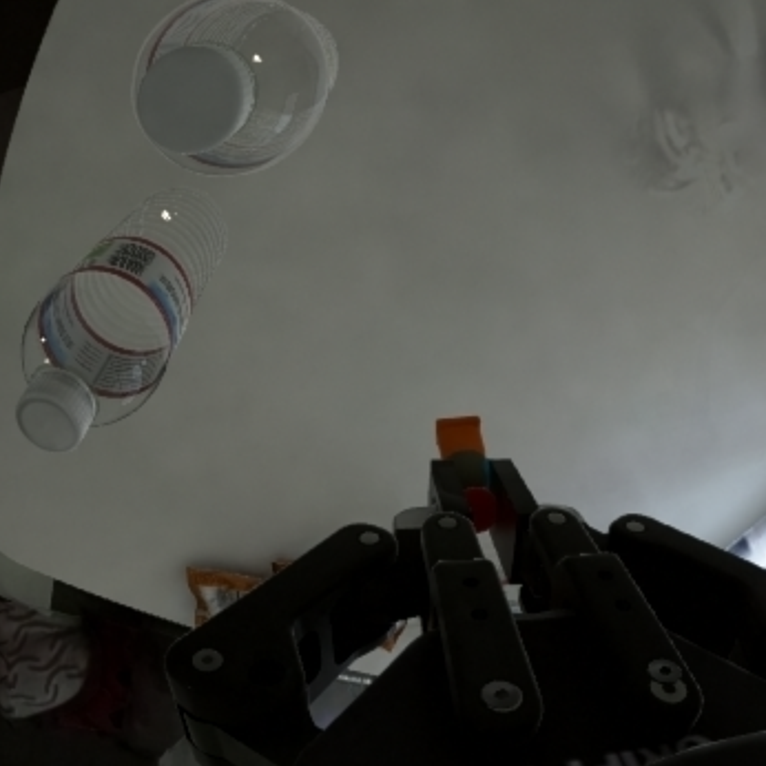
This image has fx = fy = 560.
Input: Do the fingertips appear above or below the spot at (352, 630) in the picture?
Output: Above
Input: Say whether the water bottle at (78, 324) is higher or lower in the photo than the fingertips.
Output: Higher
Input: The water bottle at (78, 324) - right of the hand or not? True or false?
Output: False
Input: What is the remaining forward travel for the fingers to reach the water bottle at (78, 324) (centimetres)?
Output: 3.0 cm
